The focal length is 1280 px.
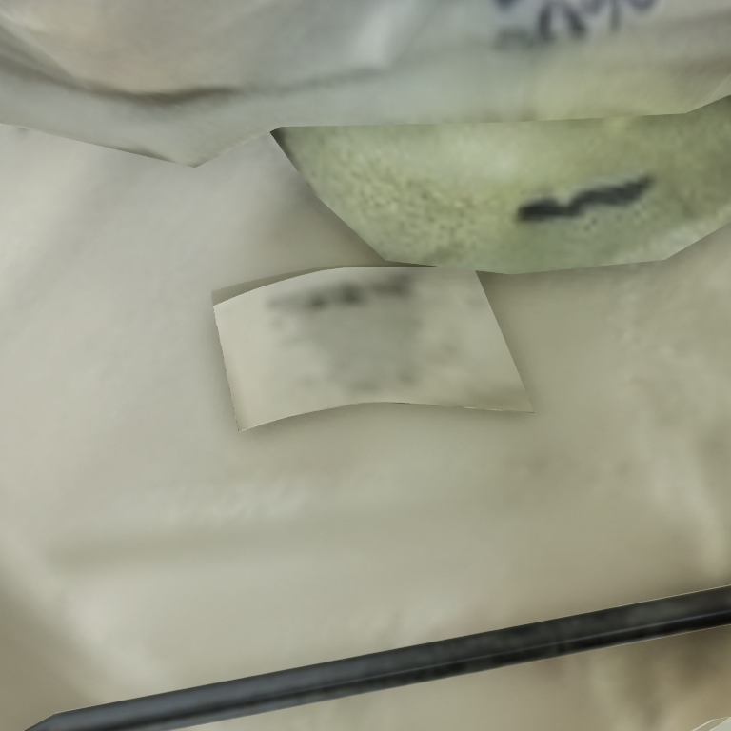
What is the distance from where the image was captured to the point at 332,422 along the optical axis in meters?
0.257

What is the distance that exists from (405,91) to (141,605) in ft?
0.366

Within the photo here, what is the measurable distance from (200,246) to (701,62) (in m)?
0.116

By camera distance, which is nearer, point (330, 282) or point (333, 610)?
point (333, 610)

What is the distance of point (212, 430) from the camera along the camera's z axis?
10.29 inches

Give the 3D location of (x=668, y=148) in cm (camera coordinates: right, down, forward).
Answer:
(5.6, -4.0, 23.8)

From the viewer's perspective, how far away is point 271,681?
19.3 centimetres

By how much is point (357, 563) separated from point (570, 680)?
0.163 ft

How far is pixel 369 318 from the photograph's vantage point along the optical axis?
0.262m

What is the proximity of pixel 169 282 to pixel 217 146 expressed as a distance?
59mm

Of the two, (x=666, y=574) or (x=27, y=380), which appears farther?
(x=27, y=380)

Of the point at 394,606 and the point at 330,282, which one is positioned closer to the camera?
the point at 394,606

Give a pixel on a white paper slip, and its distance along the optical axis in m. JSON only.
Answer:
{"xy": [408, 353], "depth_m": 0.257}

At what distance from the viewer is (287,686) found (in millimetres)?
192

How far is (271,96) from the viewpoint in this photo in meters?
0.216

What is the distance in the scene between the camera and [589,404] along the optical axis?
0.246 m

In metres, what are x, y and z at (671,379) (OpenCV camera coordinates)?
(0.057, 0.003, 0.239)

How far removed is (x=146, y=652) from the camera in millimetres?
245
